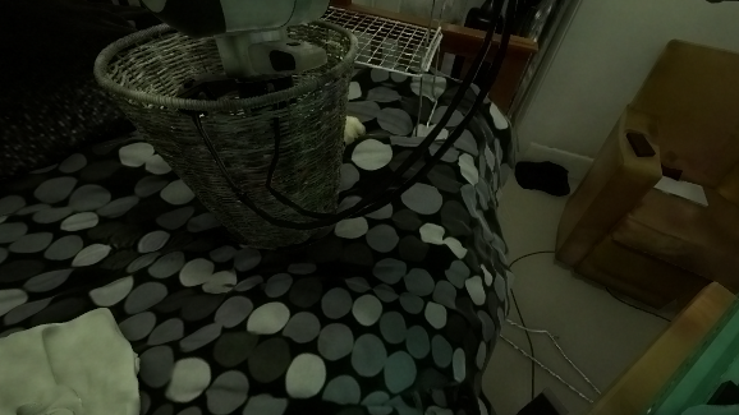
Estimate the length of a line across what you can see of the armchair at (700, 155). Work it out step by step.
Physical size ≈ 100.3 cm
Edge pixels: (662, 307), (727, 49)
Size in pixels = sqrt((727 - 662)^2 + (307 - 49)^2) = 266 px
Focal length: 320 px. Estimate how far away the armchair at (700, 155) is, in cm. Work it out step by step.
Distance from the camera = focal length * physical size / size in pixels = 320 * 100.3 / 266 = 120.7 cm
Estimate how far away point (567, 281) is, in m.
1.43
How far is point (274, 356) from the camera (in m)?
0.35
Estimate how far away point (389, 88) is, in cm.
86.1
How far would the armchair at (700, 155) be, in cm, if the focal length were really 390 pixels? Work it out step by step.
Distance from the camera = focal length * physical size / size in pixels = 390 * 100.3 / 266 = 147.1 cm
